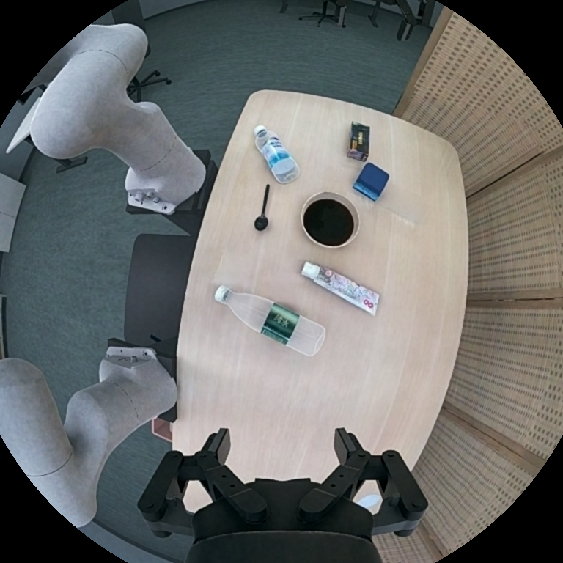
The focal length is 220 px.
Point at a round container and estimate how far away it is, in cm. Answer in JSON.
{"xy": [332, 212], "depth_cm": 43.1}
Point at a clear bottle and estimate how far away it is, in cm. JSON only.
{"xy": [284, 174], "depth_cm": 42.6}
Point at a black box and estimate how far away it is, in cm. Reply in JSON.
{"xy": [358, 149], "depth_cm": 44.8}
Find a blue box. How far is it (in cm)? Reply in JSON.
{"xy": [377, 181], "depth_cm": 42.3}
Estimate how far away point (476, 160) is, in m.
0.514
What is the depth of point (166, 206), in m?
0.446
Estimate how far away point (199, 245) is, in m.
0.464
